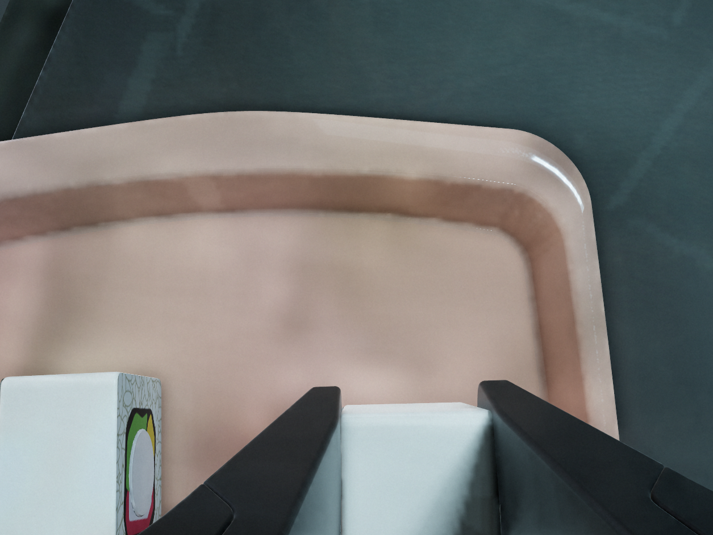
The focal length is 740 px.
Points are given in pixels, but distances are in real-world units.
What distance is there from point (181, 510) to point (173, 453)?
0.304 ft

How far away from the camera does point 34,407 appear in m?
0.127

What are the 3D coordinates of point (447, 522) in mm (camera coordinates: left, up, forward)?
(-11, -32, 93)

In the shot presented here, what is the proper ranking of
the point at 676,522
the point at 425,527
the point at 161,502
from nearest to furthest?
1. the point at 676,522
2. the point at 425,527
3. the point at 161,502

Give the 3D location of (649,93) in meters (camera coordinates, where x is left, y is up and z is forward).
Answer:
(-0.069, 0.041, 0.175)

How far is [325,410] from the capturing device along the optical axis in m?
0.094

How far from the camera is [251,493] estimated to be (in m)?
0.070

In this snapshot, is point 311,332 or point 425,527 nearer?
point 425,527

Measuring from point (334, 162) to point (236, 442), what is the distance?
62 mm

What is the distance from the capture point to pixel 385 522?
0.093 m

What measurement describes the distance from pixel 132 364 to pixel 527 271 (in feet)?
0.288

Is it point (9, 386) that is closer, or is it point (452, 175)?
point (9, 386)

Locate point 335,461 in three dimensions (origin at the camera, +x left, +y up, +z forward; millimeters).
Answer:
(2, -23, 89)

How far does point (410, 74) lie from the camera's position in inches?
6.89

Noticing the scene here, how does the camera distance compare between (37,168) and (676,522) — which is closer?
(676,522)

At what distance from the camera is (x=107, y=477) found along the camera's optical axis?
0.125 m

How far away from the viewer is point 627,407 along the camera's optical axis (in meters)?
0.161

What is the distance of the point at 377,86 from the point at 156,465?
0.097 metres

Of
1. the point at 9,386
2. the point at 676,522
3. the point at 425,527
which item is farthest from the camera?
the point at 9,386

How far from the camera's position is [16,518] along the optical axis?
0.123 meters

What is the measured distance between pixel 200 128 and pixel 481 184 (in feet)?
0.198

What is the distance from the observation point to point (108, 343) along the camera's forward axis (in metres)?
0.160
